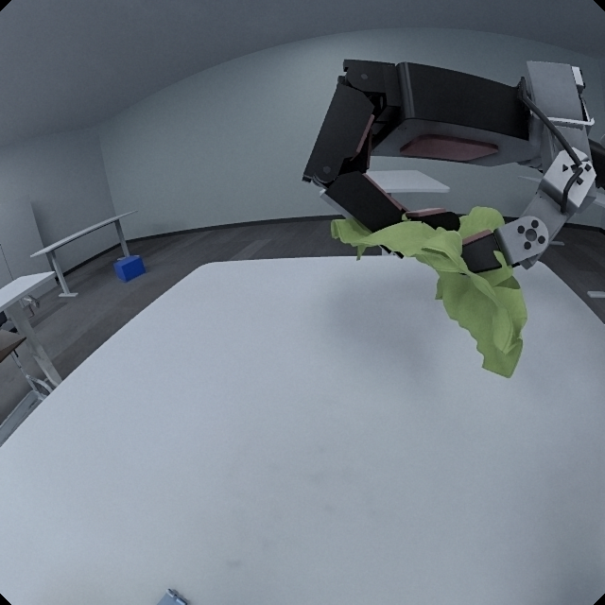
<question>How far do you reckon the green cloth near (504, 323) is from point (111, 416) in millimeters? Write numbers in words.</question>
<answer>Three hundred seventy-one millimetres</answer>
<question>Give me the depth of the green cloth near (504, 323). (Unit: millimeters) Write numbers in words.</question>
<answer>One hundred sixteen millimetres</answer>
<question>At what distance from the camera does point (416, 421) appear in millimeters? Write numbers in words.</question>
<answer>Two hundred twenty-five millimetres</answer>
